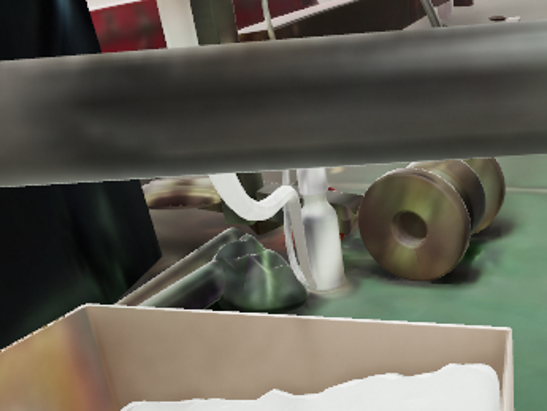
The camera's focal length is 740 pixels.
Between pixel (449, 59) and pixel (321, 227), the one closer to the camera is pixel (449, 59).
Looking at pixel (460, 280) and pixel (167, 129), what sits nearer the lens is pixel (167, 129).
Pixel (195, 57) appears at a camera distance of 14.9 centimetres.
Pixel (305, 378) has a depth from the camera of 50.9 centimetres.
